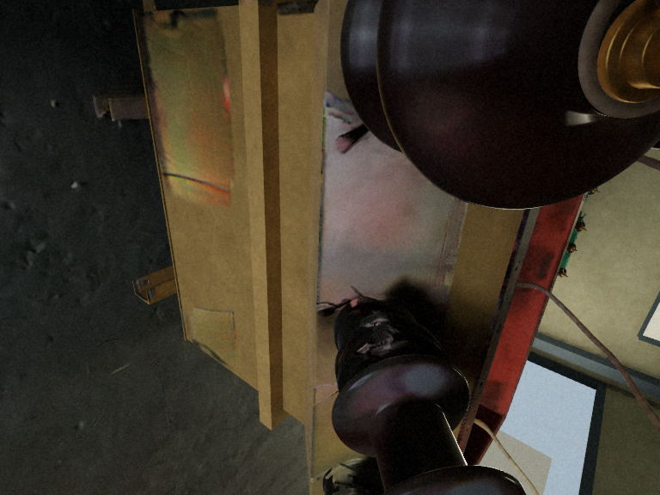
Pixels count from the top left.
- the cream wire at <480, 424>-the brown insulator at <411, 412> closer to camera: the brown insulator
- d(the cream wire at <480, 424>, the brown insulator at <411, 412>): 314 mm
- sensor-to-pixel <307, 125> distance: 528 mm
- real distance pixel <307, 125> to pixel <45, 323>: 709 mm
- true distance pixel <264, 380> to pixel <243, 248>: 274 mm
- pixel <207, 266> z-depth: 825 mm
